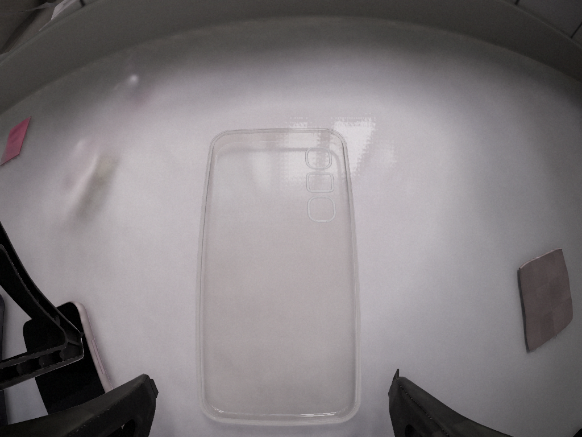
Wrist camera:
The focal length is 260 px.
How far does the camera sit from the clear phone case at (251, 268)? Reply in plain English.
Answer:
0.125 metres or so.
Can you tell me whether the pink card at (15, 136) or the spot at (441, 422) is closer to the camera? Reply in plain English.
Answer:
That would be the spot at (441, 422).
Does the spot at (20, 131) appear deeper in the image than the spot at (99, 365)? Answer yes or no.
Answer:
yes
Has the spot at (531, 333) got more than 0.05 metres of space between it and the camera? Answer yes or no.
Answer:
yes
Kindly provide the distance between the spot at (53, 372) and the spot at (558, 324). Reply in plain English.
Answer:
~0.337 metres
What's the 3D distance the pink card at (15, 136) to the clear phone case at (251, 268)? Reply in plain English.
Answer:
The distance is about 0.295 metres.
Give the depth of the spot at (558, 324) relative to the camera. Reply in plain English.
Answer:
Estimated at 0.107 metres.
